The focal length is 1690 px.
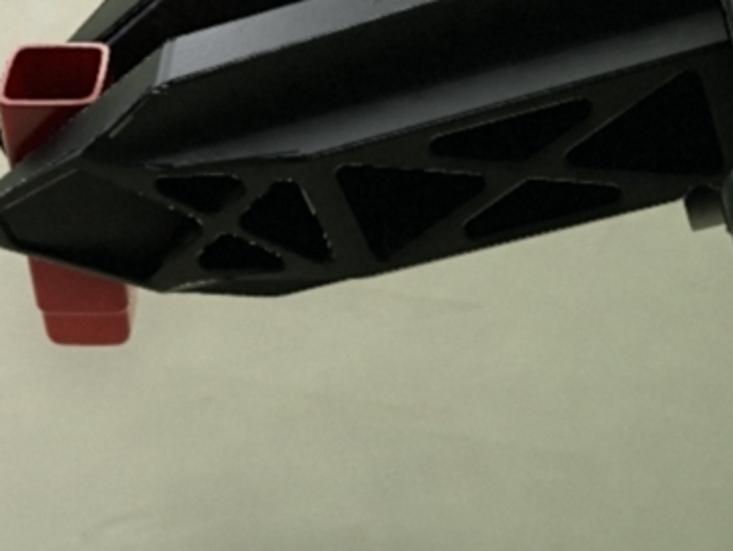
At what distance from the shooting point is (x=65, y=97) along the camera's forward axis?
0.584 ft

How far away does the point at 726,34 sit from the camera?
0.142 m

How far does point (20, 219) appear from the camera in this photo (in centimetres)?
17.2

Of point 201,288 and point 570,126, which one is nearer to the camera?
point 570,126

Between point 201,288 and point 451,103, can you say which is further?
point 201,288

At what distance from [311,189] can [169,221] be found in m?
0.023

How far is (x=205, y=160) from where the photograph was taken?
155 millimetres

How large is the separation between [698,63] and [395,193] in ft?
0.110

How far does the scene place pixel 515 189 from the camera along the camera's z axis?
160mm

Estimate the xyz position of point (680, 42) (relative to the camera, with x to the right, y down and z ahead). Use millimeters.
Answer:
(26, -20, 143)

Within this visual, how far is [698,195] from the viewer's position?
0.507 ft

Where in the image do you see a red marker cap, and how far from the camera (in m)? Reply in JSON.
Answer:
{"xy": [30, 69], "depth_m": 0.176}

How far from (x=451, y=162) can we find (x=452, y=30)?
0.012 meters

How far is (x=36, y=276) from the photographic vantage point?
183 mm

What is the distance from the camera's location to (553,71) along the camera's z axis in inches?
5.77

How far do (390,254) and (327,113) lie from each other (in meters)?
0.015

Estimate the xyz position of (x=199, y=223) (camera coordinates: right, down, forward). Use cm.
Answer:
(-1.6, -0.5, 16.4)
